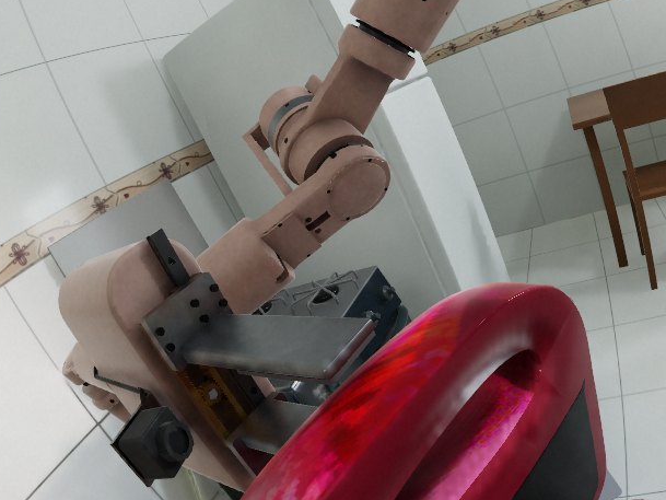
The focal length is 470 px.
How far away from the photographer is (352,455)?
0.361 feet

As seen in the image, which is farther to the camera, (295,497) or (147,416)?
(147,416)

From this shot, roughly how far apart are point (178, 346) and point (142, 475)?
0.060 m

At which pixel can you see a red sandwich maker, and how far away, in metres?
[468, 464], 0.153 metres

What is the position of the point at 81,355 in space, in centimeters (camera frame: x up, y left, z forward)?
(-7.6, 19.1, 31.7)

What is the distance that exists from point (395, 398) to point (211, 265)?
0.265 m

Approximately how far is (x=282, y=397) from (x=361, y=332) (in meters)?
0.100

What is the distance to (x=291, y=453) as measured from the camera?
0.122 meters

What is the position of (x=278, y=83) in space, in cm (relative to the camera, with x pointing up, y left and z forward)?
(52.0, 17.2, 141.2)

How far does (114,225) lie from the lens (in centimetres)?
121.9

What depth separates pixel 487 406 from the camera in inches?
7.00

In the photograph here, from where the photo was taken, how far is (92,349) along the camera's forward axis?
23.9cm

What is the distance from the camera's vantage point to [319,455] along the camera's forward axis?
115mm

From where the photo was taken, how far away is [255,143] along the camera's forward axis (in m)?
0.440

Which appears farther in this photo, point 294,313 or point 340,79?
point 294,313

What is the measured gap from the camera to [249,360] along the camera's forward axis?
0.504ft

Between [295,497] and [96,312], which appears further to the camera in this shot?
[96,312]

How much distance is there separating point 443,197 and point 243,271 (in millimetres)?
1273
